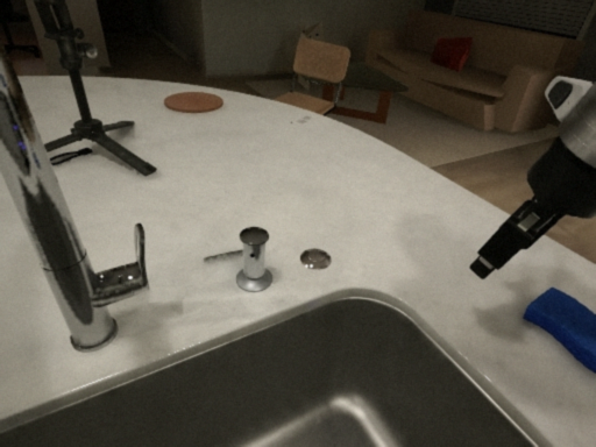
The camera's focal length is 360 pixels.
[request] Depth of the round trivet at [184, 99] from the viewer? Round it. Spell it out.
[reply] Forty-three inches.
[request] Is the spot at pixel [169, 426] or is the faucet handle at [133, 271] the farther one from the camera?
[reply] The spot at pixel [169, 426].
[request] whats closer to the camera the black tripod stand at [73, 49] or the soap dispenser pump at [260, 285]
[reply] The soap dispenser pump.
[request] If you measured straight from the black tripod stand at [73, 49] to the spot at pixel [151, 174] with a ruler, what would you get? Round it. Spell it out.
[reply] Ten inches.
[request] What's the depth of the blue sponge at [568, 316] in this frame? Round it. Spell it out.
[reply] Eighteen inches.
[request] Give an estimate of the distance between the spot at pixel [290, 271] and the round trivet at [184, 99]. Round it. Spell it out.
[reply] Thirty-one inches.
[request] Report the depth value at the spot at pixel [8, 130]. Round it. Spell it out.
[reply] Ten inches.
